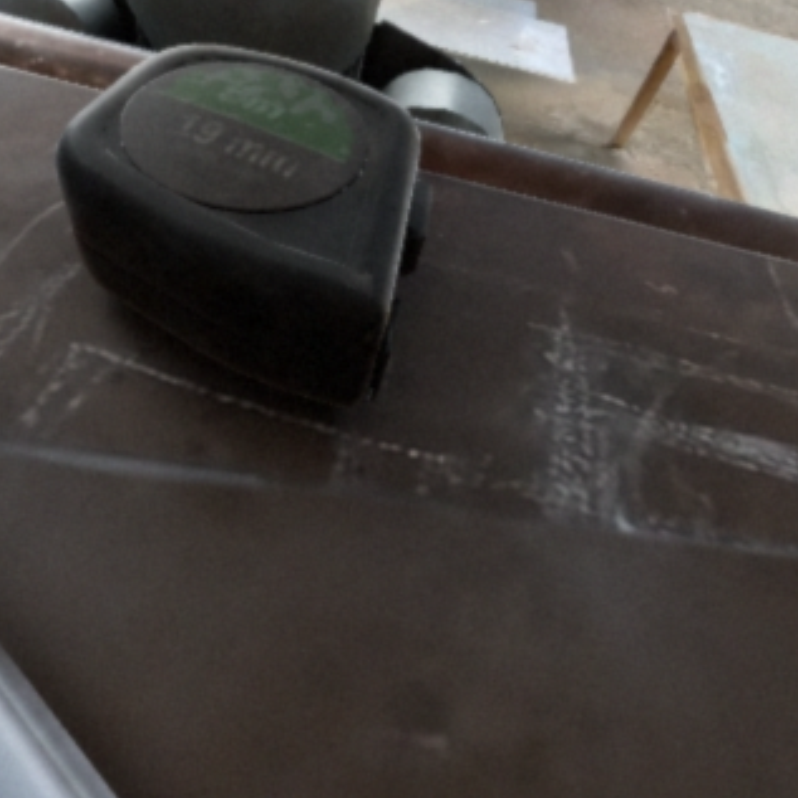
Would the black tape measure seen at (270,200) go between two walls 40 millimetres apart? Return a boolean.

false

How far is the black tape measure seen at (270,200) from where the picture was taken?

113 millimetres

